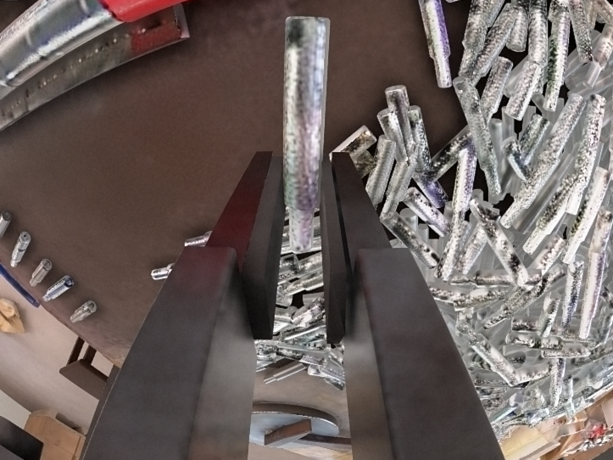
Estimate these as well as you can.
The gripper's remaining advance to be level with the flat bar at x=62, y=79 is 2 in.
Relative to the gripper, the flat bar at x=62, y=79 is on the left.
